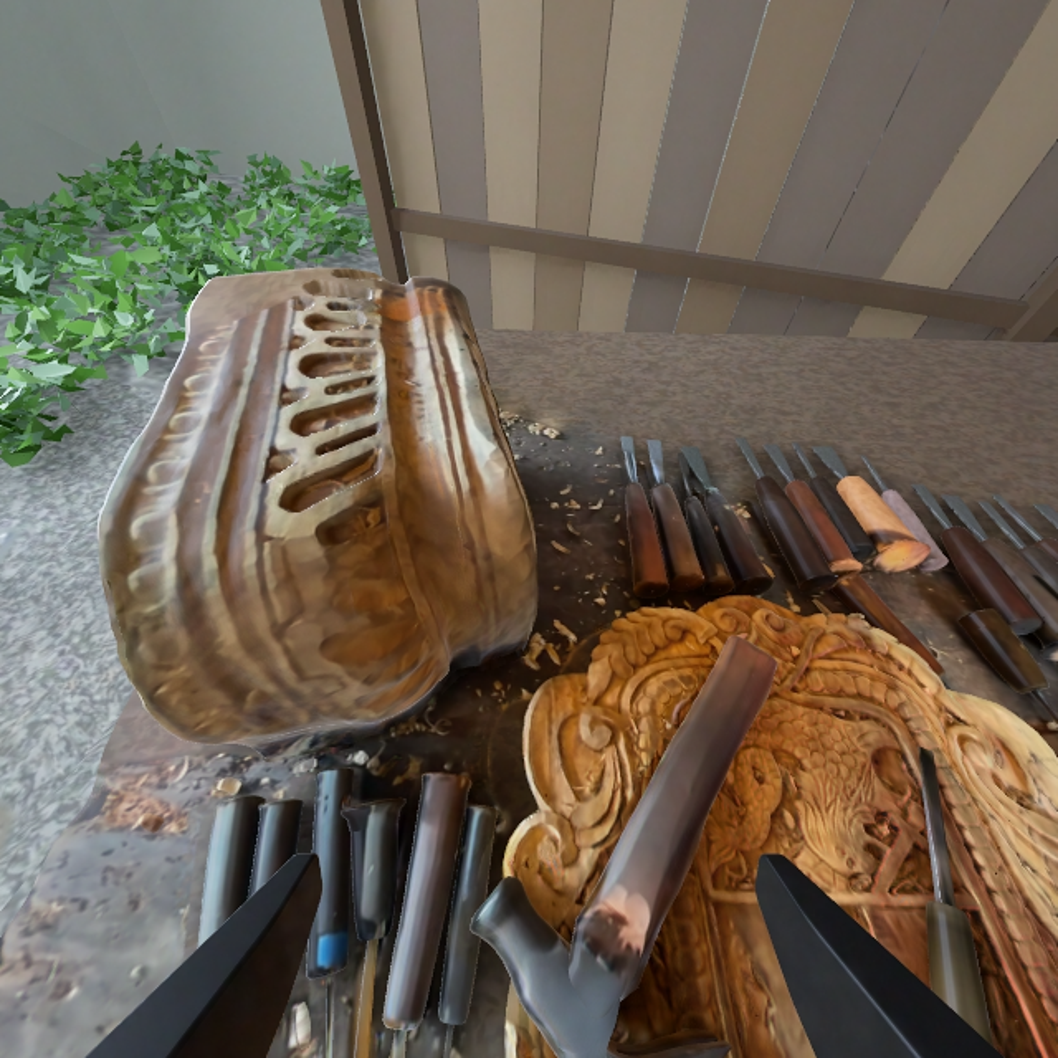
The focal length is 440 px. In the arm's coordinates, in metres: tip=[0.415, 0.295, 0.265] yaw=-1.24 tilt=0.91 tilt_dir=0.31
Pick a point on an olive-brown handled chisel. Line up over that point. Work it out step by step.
Olive-brown handled chisel: at (959, 982)
Going straight down, the gripper lands at: (524, 875)
Error right in the image ~ 0.219 m
Error up in the image ~ -0.042 m
Image right, in the arm's axes = (cos(yaw), sin(yaw)) = (cos(-1.24), sin(-1.24)) = (0.325, -0.946)
Image up, in the arm's axes = (-sin(yaw), cos(yaw)) = (0.946, 0.325)
Move = error right * image right + error up * image up = 0.219 * (0.325, -0.946) + (-0.042) * (0.946, 0.325) = (0.031, -0.221) m
Target = tip + move = (0.415, 0.295) + (0.031, -0.221) = (0.446, 0.074) m
Length of the move = sqrt(0.031**2 + (-0.221)**2) = 0.223 m
Already lined up (within 0.02 m)? 0.223 >= 0.02, so no
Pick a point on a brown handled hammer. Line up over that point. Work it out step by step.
Brown handled hammer: at (633, 886)
Going straight down, the gripper lands at: (524, 875)
Error right in the image ~ 0.058 m
Error up in the image ~ -0.005 m
Image right, in the arm's axes = (cos(yaw), sin(yaw)) = (cos(-1.24), sin(-1.24)) = (0.325, -0.946)
Image up, in the arm's axes = (-sin(yaw), cos(yaw)) = (0.946, 0.325)
Move = error right * image right + error up * image up = 0.058 * (0.325, -0.946) + (-0.005) * (0.946, 0.325) = (0.014, -0.056) m
Target = tip + move = (0.415, 0.295) + (0.014, -0.056) = (0.429, 0.239) m
Length of the move = sqrt(0.014**2 + (-0.056)**2) = 0.058 m
Already lined up (within 0.02 m)? 0.058 >= 0.02, so no
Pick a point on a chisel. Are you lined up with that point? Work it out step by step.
Chisel: at (326, 946)
Going straight down, the gripper lands at: (524, 875)
Error right in the image ~ -0.122 m
Error up in the image ~ -0.034 m
Image right, in the arm's axes = (cos(yaw), sin(yaw)) = (cos(-1.24), sin(-1.24)) = (0.325, -0.946)
Image up, in the arm's axes = (-sin(yaw), cos(yaw)) = (0.946, 0.325)
Move = error right * image right + error up * image up = -0.122 * (0.325, -0.946) + (-0.034) * (0.946, 0.325) = (-0.072, 0.104) m
Target = tip + move = (0.415, 0.295) + (-0.072, 0.104) = (0.343, 0.399) m
Length of the move = sqrt((-0.072)**2 + 0.104**2) = 0.126 m
Lined up (within 0.02 m)? 0.126 >= 0.02, so no
